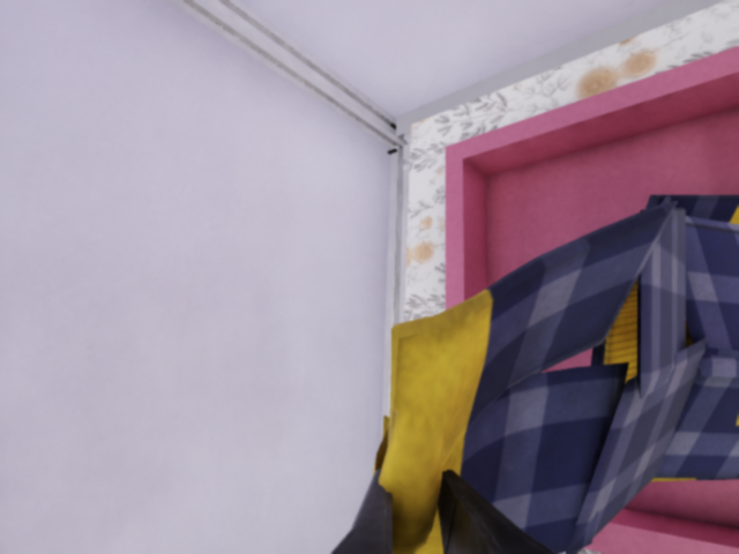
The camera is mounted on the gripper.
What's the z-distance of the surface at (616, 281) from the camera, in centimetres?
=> Roughly 13.0 cm.
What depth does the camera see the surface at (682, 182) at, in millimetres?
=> Roughly 405 mm.
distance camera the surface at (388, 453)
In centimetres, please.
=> Roughly 9.5 cm.
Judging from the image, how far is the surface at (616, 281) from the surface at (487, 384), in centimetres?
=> Roughly 4.8 cm.
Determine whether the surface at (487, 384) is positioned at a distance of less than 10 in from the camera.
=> Yep.
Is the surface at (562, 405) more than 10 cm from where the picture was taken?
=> Yep.
